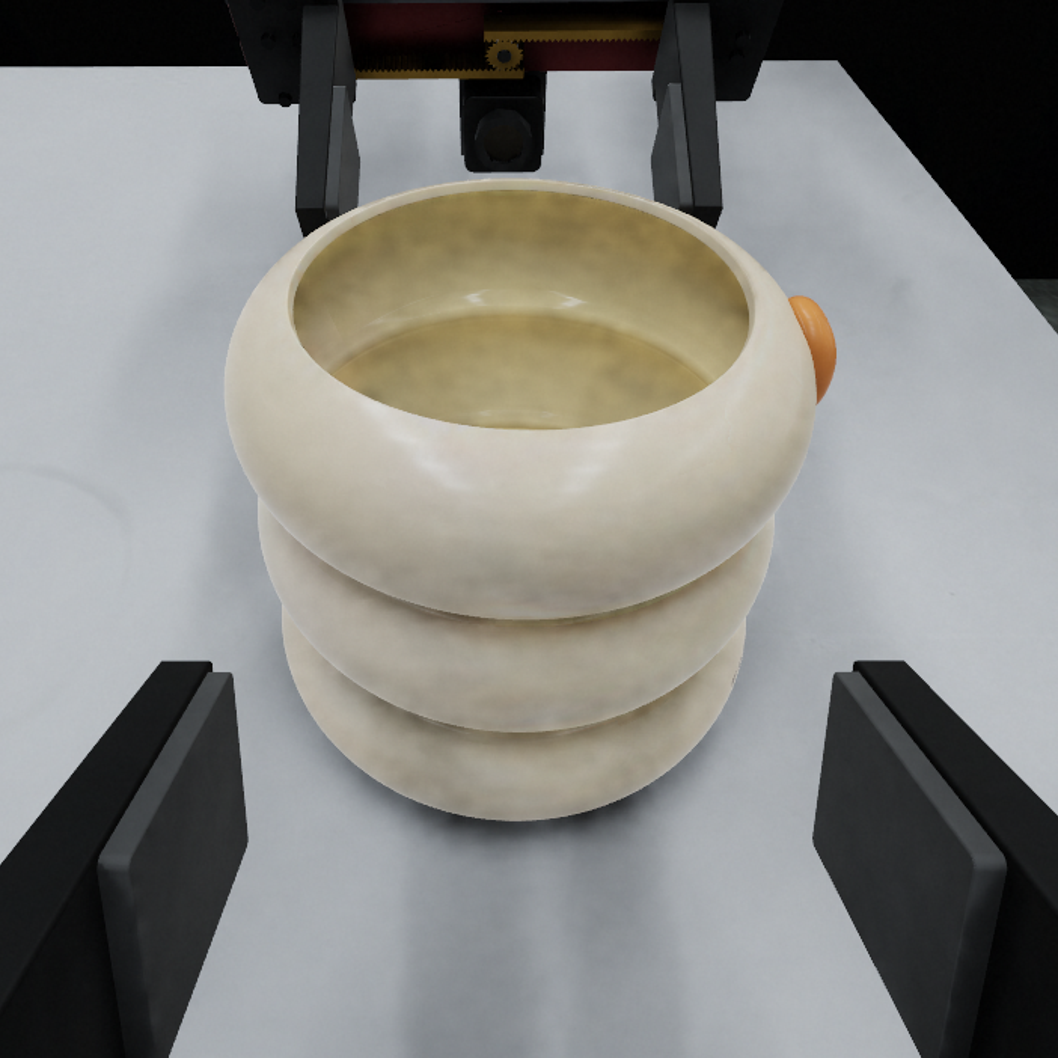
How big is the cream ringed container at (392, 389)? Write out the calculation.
Physical size ≈ 12.7 cm
Edge pixels: (393, 789), (587, 184)
Size in pixels = √((587 - 393)² + (789 - 184)²) = 635 px
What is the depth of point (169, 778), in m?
0.096
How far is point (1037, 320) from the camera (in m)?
0.317
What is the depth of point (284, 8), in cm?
23.0
